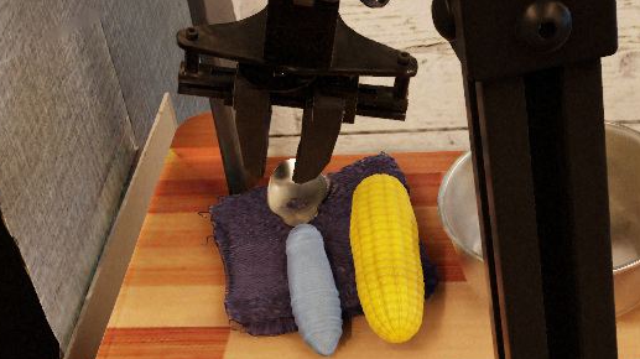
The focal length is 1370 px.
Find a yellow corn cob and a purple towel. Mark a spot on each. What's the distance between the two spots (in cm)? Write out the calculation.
Yellow corn cob: at (376, 218), depth ≈ 65.3 cm
Purple towel: at (260, 282), depth ≈ 68.6 cm
Difference in the image plane ≈ 6.5 cm
Depth difference = 68.6 - 65.3 = 3.3 cm
Straight-line distance = √(difference in the image plane² + depth difference²) = √(6.5² + 3.3²) = 7.3 cm
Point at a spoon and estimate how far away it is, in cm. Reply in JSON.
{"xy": [315, 285], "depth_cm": 66.0}
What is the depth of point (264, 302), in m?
0.673
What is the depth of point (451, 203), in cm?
66.2
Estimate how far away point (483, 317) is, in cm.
65.4
